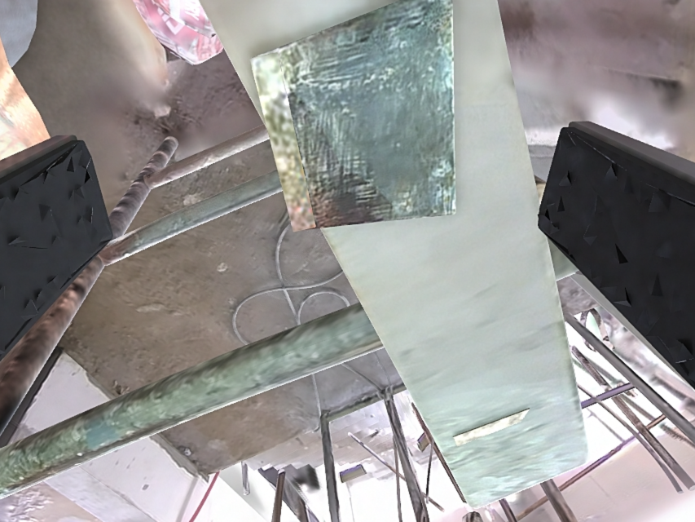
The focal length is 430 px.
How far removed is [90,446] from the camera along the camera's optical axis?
1.135 feet

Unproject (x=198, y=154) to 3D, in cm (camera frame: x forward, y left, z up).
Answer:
(99.7, 35.0, 24.9)

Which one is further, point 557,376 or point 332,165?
point 557,376

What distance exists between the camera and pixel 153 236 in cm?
70.5

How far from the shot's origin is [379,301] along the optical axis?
10.10 inches

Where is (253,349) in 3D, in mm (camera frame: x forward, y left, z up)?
(347, 76, -71)

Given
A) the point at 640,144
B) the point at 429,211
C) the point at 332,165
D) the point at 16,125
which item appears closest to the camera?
the point at 640,144

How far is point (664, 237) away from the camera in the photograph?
6.2 centimetres

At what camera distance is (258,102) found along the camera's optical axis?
0.19 m

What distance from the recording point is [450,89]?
0.20 metres

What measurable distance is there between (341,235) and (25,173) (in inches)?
6.69

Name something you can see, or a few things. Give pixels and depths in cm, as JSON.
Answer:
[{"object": "weathered teal-green plate", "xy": [385, 117], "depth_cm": 20.1}, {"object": "flat beige strip", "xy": [496, 426], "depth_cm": 33.1}, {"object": "pale green plank", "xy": [446, 337], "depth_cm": 27.9}]

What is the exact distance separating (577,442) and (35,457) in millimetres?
446

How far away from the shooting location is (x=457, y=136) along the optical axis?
213 mm

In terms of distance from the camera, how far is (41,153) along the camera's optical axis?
0.245ft

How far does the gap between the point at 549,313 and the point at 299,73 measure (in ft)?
0.69

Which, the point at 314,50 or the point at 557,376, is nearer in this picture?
the point at 314,50

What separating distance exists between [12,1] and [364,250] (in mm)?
1214
